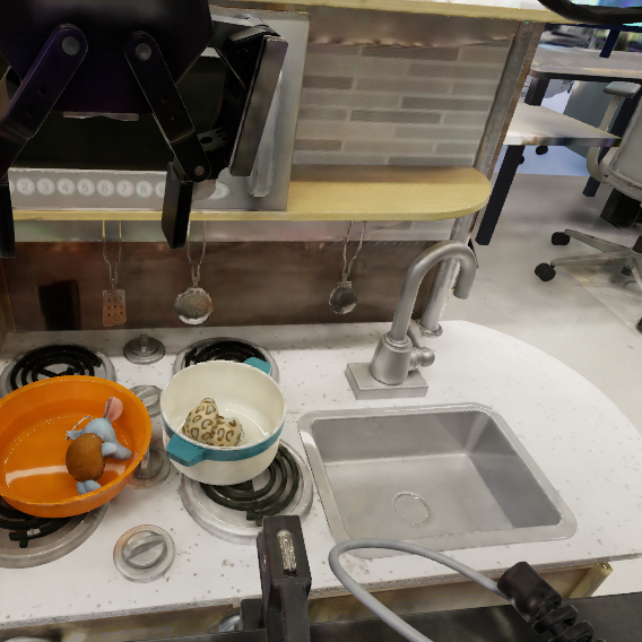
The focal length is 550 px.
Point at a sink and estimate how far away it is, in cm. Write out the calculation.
Position in the image: (451, 501)
Opposite edges: (315, 484), (542, 472)
Size in the image = √((542 - 315)² + (484 - 472)²) = 227 px
Actual size ≈ 25.2 cm
Depth = focal length × actual size / size in the image = 550 × 25.2 / 227 = 61.1 cm
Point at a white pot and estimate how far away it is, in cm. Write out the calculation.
Position in the image: (240, 387)
Opposite edges: (219, 360), (229, 484)
Size in the image = √((229 - 219)² + (484 - 360)²) = 124 px
Actual size ≈ 13.2 cm
Depth = focal length × actual size / size in the image = 550 × 13.2 / 124 = 58.5 cm
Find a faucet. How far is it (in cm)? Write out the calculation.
Position in the image: (406, 379)
Opposite edges: (349, 385), (417, 360)
Size in the image = √((417 - 349)² + (385 - 360)²) = 72 px
Actual size ≈ 8.7 cm
Depth = focal length × actual size / size in the image = 550 × 8.7 / 72 = 66.5 cm
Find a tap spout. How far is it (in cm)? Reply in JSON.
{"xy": [468, 265], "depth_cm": 61.9}
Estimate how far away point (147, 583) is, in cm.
45.8
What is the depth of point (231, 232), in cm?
66.0
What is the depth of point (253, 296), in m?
0.756
